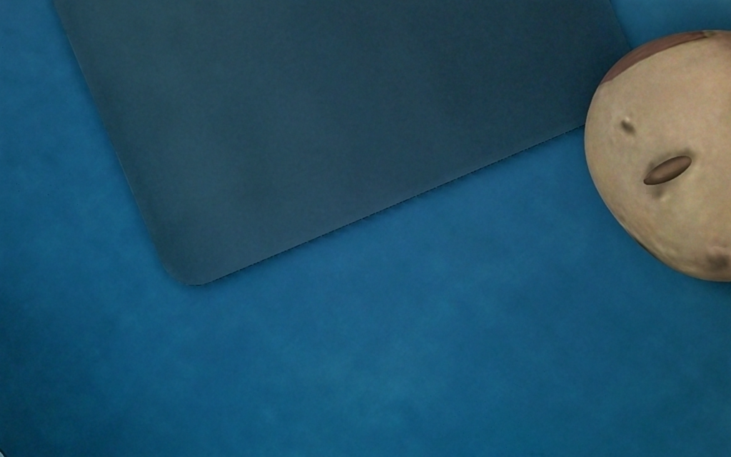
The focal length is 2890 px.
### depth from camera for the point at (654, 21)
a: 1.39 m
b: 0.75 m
a

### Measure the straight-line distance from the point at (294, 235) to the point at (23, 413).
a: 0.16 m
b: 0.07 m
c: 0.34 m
a

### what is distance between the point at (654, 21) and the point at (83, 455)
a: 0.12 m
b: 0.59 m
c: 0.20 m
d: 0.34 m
d

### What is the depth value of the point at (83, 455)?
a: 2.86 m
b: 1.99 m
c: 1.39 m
c

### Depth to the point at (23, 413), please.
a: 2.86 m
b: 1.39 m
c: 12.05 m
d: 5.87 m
b

